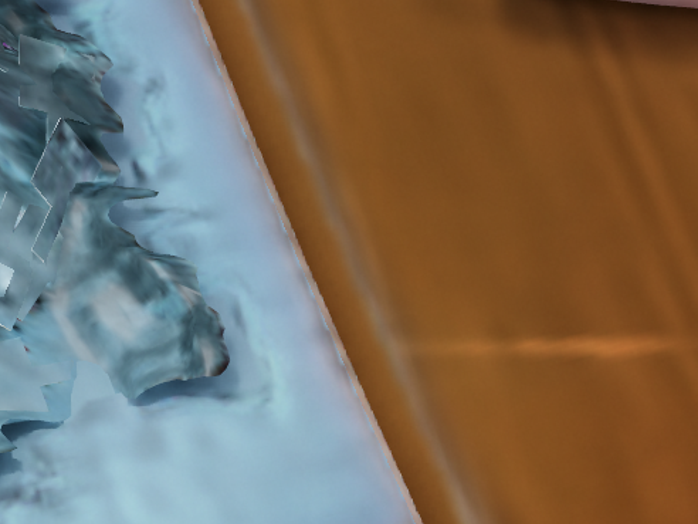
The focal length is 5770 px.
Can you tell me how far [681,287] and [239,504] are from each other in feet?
0.201

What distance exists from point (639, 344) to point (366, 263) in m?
0.033

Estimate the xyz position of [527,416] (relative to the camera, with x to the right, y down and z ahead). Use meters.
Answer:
(0.020, 0.017, 0.646)

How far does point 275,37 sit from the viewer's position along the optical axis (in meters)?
0.675

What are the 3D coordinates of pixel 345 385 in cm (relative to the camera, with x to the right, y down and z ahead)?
(0.0, 1.4, 63.7)

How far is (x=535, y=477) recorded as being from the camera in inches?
25.25

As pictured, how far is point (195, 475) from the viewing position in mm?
631

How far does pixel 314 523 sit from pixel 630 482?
3.8 centimetres

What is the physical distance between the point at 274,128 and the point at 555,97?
3.3 centimetres

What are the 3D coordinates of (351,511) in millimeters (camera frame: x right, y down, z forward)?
(0, 27, 628)

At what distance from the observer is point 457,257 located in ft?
2.158

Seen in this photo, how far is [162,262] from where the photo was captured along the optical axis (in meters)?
0.638

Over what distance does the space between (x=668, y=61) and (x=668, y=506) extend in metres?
0.061

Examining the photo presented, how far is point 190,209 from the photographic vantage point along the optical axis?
2.132 ft

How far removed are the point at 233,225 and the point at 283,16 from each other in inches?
1.49

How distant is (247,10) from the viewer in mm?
677

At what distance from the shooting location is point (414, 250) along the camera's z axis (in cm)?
65.8

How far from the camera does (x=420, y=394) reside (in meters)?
0.648

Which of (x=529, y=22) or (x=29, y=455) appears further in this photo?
(x=529, y=22)
